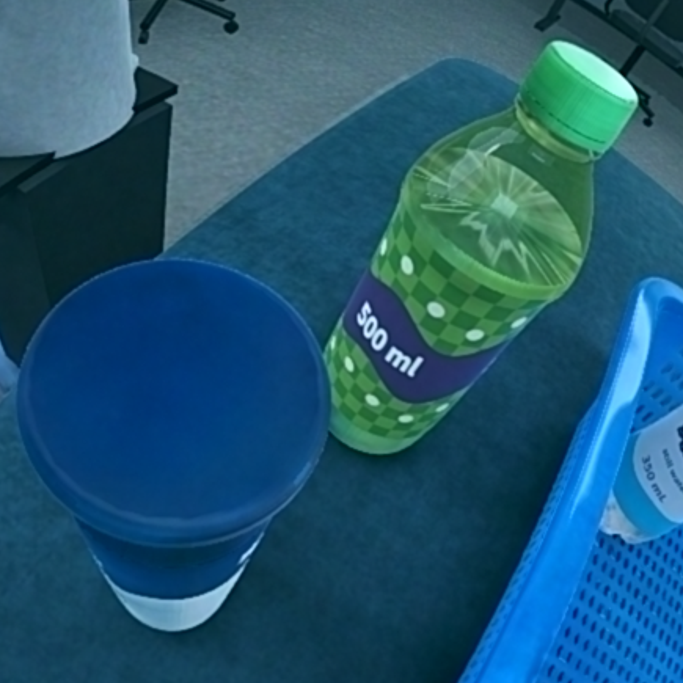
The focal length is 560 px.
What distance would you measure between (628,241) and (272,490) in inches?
19.80

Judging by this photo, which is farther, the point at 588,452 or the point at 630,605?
the point at 630,605

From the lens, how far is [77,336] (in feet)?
0.260

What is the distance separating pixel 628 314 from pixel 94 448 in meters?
0.243

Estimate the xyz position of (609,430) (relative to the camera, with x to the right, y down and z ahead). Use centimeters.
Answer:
(10.2, 3.0, 19.4)

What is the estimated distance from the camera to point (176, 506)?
0.070 m

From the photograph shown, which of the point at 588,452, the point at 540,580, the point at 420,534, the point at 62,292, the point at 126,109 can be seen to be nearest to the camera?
the point at 540,580

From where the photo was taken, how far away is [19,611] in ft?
0.616

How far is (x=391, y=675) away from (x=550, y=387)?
204 mm

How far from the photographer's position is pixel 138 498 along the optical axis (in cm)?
6.9

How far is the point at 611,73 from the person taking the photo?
13.8 cm

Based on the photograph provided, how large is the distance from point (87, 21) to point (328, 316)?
239 millimetres

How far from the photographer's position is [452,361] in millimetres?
202

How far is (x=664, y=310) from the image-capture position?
0.869ft

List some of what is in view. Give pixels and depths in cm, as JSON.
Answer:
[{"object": "clear water bottle", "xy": [655, 473], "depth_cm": 24.4}, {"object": "green bottle", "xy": [413, 322], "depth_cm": 19.3}]

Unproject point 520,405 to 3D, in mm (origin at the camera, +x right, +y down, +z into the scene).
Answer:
(107, 36, 324)

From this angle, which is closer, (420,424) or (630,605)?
(420,424)

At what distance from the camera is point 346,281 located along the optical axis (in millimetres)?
337
